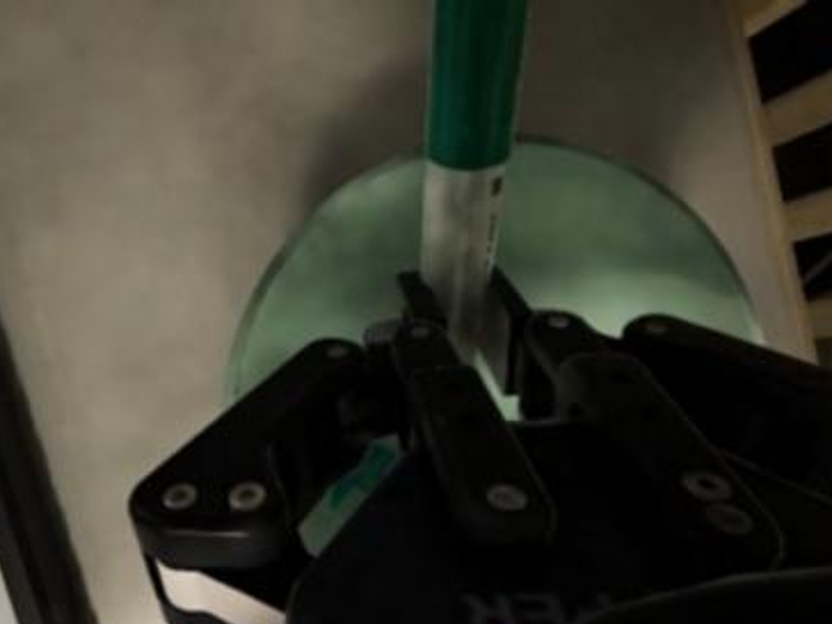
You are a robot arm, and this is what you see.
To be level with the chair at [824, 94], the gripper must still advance 16 cm.
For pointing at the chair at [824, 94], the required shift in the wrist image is up.
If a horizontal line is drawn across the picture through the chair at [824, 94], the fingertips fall below it.
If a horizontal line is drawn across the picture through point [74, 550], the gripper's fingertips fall above it.
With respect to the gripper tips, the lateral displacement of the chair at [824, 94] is 22 cm right.
